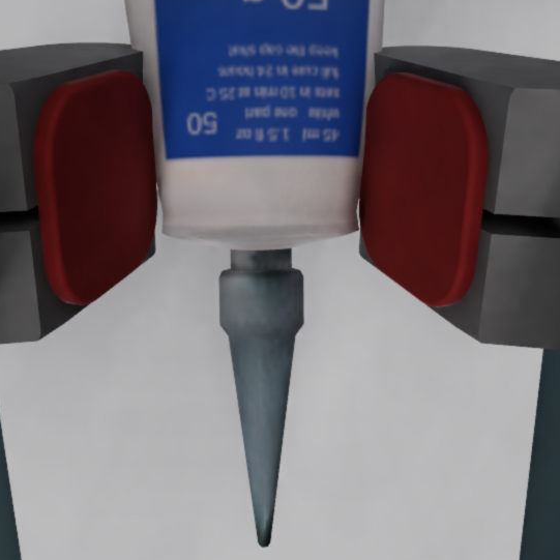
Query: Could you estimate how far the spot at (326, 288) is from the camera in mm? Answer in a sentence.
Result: The camera sees the spot at (326, 288) at a depth of 210 millimeters.
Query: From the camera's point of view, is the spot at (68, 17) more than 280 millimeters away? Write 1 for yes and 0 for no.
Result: 0
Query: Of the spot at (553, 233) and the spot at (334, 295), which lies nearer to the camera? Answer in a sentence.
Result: In the comparison between the spot at (553, 233) and the spot at (334, 295), the closer to the camera is the spot at (553, 233).
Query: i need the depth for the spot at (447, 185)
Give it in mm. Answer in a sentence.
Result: Along the camera's viewing axis, the spot at (447, 185) is 108 millimeters out.
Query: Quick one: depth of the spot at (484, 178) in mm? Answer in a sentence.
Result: From the look of it, the spot at (484, 178) is 104 millimeters from the camera.
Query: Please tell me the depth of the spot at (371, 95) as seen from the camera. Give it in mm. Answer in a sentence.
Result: Measured from the camera, the spot at (371, 95) is 126 millimeters away.
